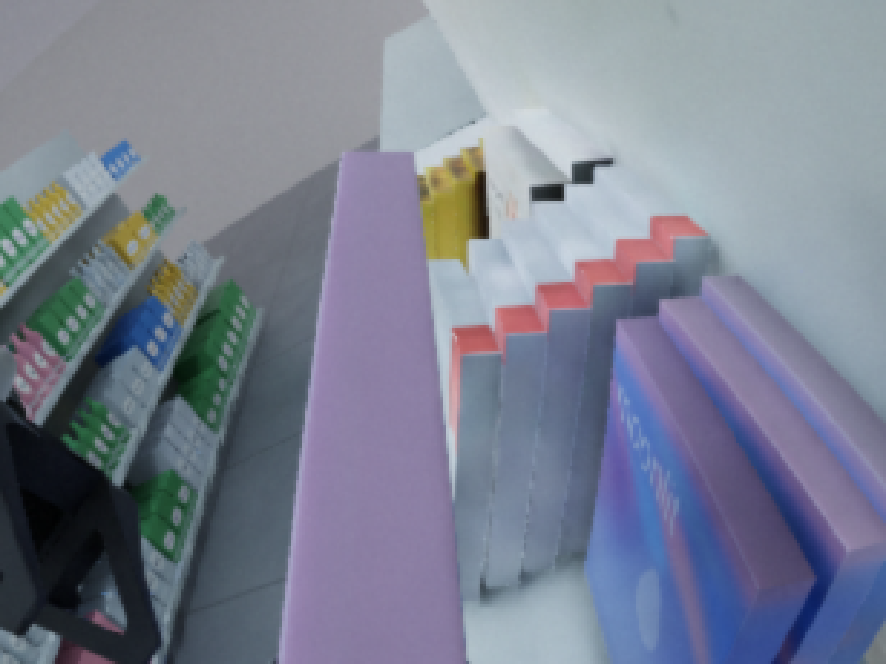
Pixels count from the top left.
[INFO] fingertip-to-blue purple box at <683, 582> distance: 14.1 cm
